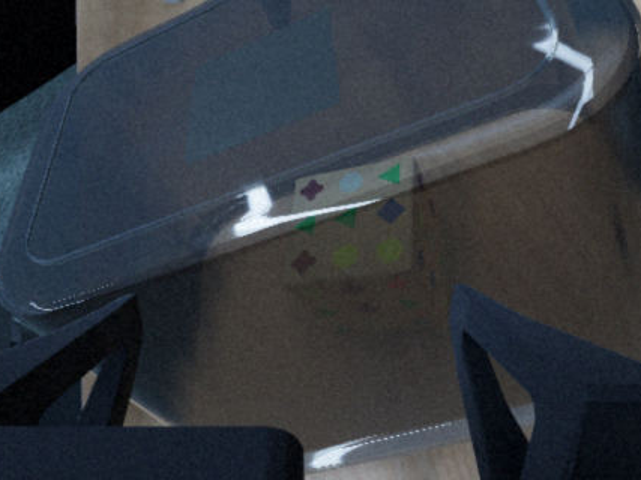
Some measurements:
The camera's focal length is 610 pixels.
Please compute the straight-line distance between point (611, 398) and point (75, 357). [centimeters] Use a full sentence.
Point (611, 398) and point (75, 357) are 10.5 cm apart.
Compute the depth of point (110, 2) in camera coordinates. [centimeters] Use a full sentence.
The camera depth at point (110, 2) is 59.5 cm.
Depth-wise, point (125, 371) or point (545, 363): which comes first? Use a full sentence.
Out of point (125, 371) and point (545, 363), closest to the camera is point (545, 363).
